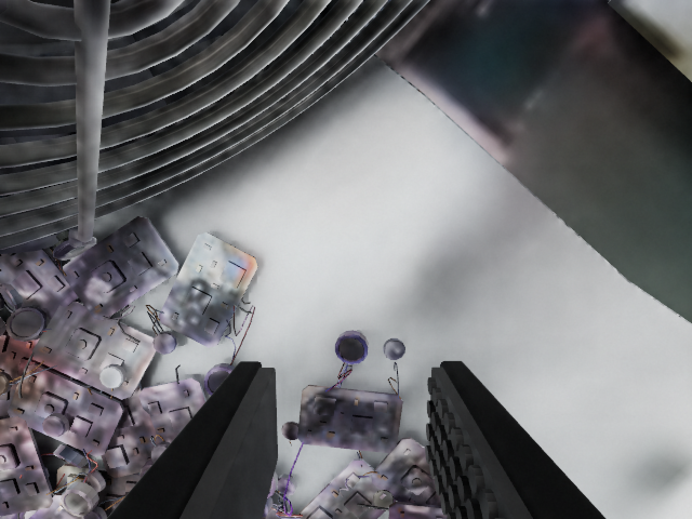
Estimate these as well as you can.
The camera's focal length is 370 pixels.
distance camera to the point at column 477, row 40: 8.3 cm
which nearer the point at column 159, row 451 vs the point at column 161, row 159: the point at column 161, row 159
the circuit board at pixel column 345, row 410 distance from viewpoint: 9.0 cm
real distance the circuit board at pixel column 345, row 410 to the point at column 161, row 159: 6.8 cm
camera depth of the point at column 687, row 190: 8.7 cm
Euclidean the point at column 477, row 40–the point at column 628, row 316: 7.4 cm
